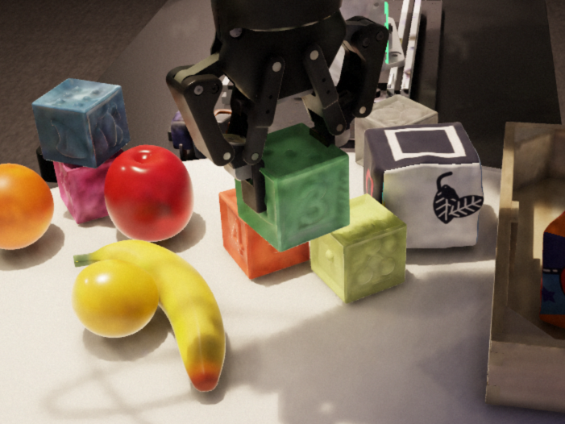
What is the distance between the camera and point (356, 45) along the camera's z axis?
21.38 inches

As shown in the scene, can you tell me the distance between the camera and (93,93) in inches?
30.09

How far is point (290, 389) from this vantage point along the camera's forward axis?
23.62 inches

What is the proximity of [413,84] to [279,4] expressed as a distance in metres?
0.68

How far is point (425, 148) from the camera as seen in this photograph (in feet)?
2.30

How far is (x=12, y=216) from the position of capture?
2.356 ft

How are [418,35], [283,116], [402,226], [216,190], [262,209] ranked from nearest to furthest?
[262,209] → [402,226] → [216,190] → [283,116] → [418,35]

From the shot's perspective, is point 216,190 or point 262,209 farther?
point 216,190

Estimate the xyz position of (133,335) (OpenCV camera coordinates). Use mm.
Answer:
(-108, 89, 656)

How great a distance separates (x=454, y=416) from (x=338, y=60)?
58.7 cm

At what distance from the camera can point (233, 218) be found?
70.9 cm

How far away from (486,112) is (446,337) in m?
0.51

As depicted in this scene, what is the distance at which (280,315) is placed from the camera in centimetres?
66.7

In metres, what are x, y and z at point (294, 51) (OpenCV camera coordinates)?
(0.007, -0.093, 0.524)

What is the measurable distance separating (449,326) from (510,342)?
9.8 centimetres

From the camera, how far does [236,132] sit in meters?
0.55

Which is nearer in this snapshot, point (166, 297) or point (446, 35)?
point (166, 297)
